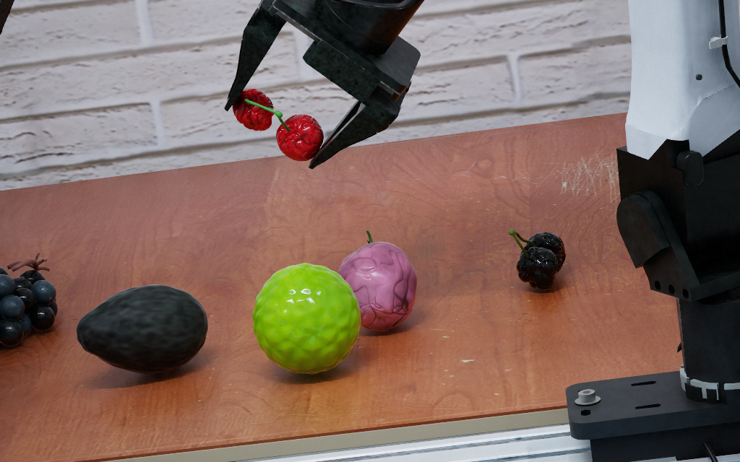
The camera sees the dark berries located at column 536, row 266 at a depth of 6.0 feet.
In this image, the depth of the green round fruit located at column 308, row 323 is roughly 5.6 feet.
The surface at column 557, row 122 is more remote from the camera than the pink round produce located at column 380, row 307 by 1.7 feet.
